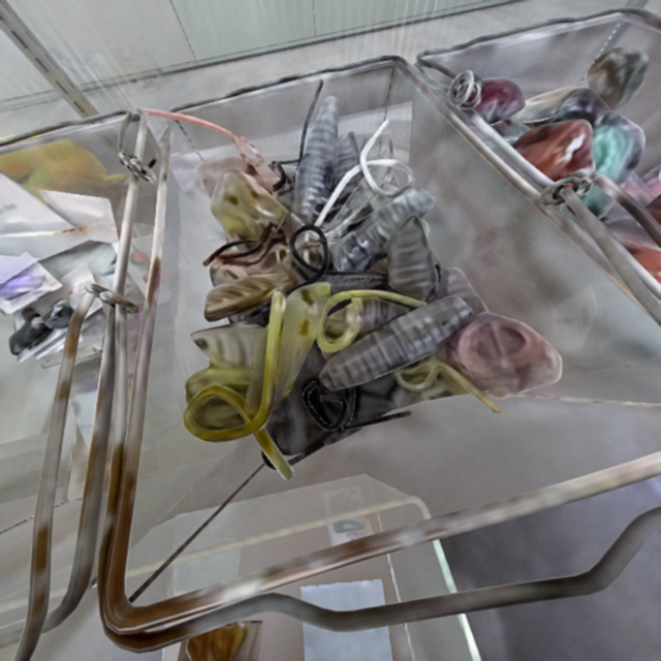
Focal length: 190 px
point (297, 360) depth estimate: 113 mm.
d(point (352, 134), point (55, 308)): 361 mm.
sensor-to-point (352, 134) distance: 205 mm.
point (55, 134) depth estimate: 192 mm.
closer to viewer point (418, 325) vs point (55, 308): Point (418, 325).
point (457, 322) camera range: 138 mm.
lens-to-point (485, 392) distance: 183 mm.
